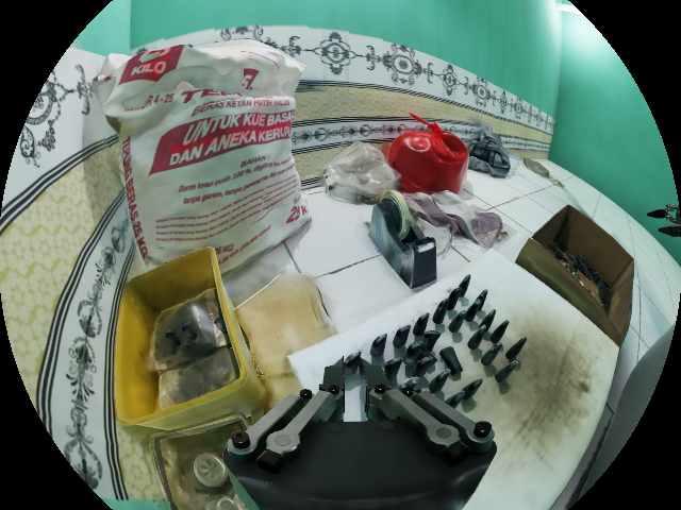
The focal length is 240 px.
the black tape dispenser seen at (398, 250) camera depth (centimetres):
39.2
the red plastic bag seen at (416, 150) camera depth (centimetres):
59.2
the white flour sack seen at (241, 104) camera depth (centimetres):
24.6
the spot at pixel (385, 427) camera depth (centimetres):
7.1
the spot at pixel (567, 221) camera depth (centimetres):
42.6
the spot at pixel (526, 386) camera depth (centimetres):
13.4
